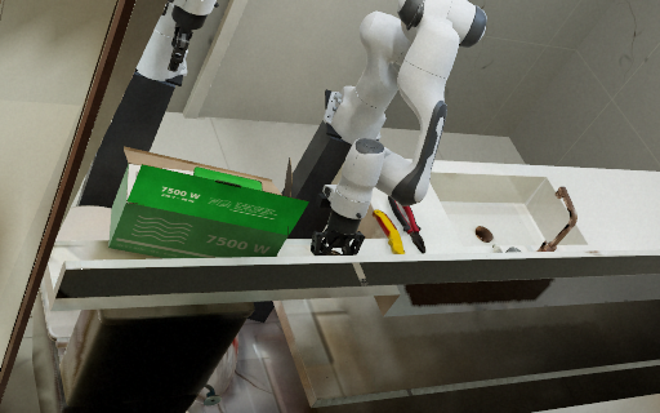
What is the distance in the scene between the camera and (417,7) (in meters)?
2.042

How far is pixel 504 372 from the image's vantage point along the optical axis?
10.179 ft

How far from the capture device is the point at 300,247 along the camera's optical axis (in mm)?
2221

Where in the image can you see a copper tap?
[567, 203]

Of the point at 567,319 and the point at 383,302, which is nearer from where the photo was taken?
the point at 383,302

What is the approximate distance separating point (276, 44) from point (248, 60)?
0.438 ft

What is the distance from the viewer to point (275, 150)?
387.0 centimetres

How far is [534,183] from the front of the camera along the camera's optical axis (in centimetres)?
293.1

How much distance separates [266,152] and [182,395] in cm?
163.9

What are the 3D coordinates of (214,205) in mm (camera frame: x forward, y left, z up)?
(1897, 248, 1)

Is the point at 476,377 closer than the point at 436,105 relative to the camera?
No

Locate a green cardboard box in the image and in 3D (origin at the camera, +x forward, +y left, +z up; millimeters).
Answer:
[236, 221], at (1945, 206, -33)

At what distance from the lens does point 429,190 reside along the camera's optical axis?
2.604 m

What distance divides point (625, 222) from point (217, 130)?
1744 millimetres

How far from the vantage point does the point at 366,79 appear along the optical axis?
2478 mm

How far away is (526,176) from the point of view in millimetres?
2876

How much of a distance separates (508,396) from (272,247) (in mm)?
1795

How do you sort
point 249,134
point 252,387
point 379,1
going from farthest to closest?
point 249,134
point 379,1
point 252,387

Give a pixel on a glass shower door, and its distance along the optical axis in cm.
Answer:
(59, 212), 161.0 cm

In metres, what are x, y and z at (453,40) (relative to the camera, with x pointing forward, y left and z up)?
(2.006, -0.280, 0.377)
